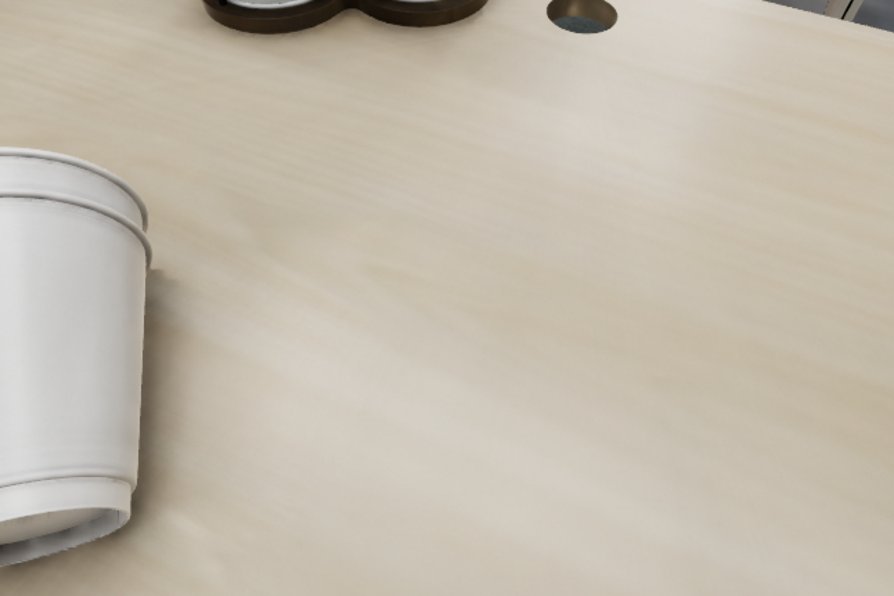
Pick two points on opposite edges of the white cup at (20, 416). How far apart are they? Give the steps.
True size ~ 13.2 cm
Opposite edges: (3, 188), (32, 560)
Apparent size = sqrt((32 - 3)**2 + (560 - 188)**2) = 373 px
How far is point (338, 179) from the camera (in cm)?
33.5
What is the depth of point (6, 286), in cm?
19.8
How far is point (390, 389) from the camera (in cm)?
26.2
